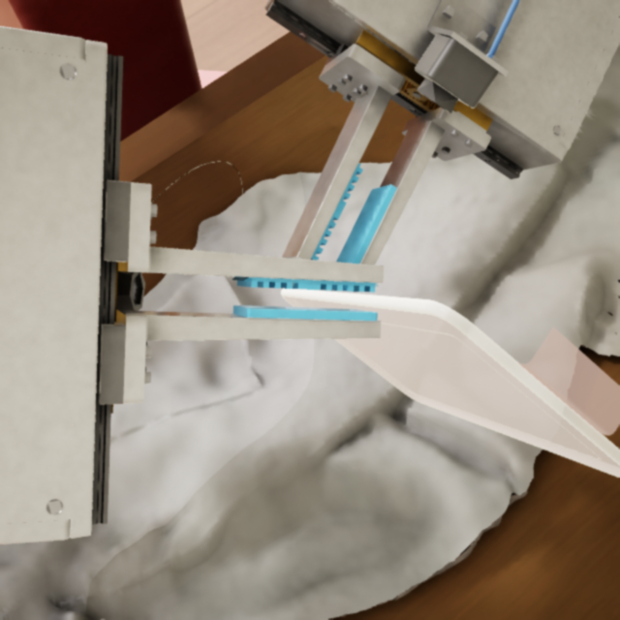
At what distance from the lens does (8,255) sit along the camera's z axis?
0.664 feet

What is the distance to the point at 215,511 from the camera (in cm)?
42.9

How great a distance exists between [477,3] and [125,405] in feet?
0.96

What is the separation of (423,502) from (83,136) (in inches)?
12.53

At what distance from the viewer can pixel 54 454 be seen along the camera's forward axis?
8.24 inches

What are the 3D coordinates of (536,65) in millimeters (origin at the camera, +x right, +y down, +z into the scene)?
(99, -107, 319)

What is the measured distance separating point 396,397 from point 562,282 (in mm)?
142

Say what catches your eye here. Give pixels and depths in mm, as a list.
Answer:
- clear box lid (441,346): 237 mm

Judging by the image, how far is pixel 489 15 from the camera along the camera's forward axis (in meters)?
0.31

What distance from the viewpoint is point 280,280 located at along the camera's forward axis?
24.1 cm

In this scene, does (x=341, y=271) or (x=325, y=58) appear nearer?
(x=341, y=271)

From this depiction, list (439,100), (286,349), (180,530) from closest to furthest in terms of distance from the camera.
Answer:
1. (439,100)
2. (180,530)
3. (286,349)

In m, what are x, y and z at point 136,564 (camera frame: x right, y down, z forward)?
(-0.102, 0.150, 0.431)

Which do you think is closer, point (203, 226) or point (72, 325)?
point (72, 325)

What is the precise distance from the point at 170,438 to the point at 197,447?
1.7cm

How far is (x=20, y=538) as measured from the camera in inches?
8.17

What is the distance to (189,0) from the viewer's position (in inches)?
63.85

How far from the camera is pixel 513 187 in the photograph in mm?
519
